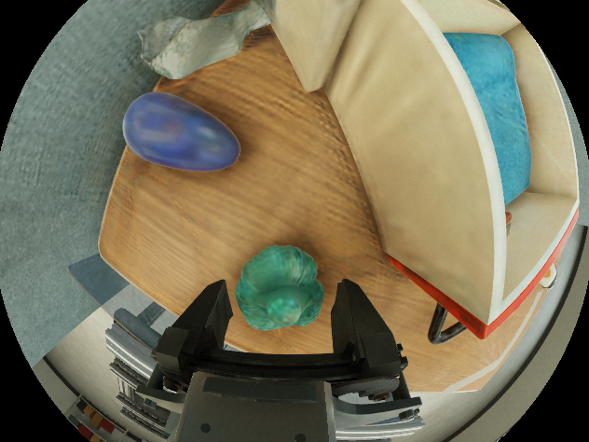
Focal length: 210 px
[request] Has the purple toy eggplant at (184, 145) got more than 50 millimetres of space between it and the camera? Return JSON.
[reply] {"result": true}
[request] Estimate the distance that separates the purple toy eggplant at (184, 145) and the green broccoli at (270, 278). Answer in millimeters. Return JSON.
[reply] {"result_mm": 77}
[request] distance camera the drawer box at (305, 26)
Answer in millimeters. Return JSON.
[reply] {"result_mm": 56}
[request] Point (408, 352) vs point (495, 103): is the first one farther from the camera? Return JSON.
[reply] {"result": true}
